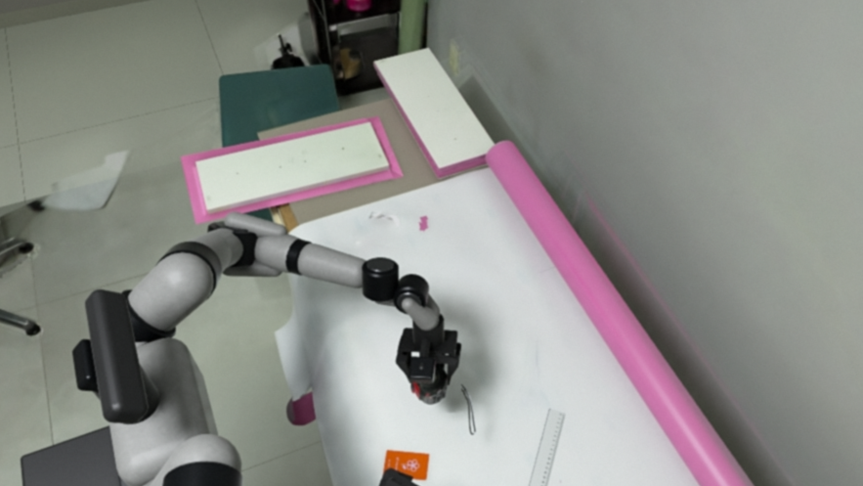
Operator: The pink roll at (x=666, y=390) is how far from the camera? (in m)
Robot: 1.45 m
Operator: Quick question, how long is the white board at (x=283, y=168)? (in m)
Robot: 0.52 m
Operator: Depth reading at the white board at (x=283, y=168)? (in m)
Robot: 1.85 m
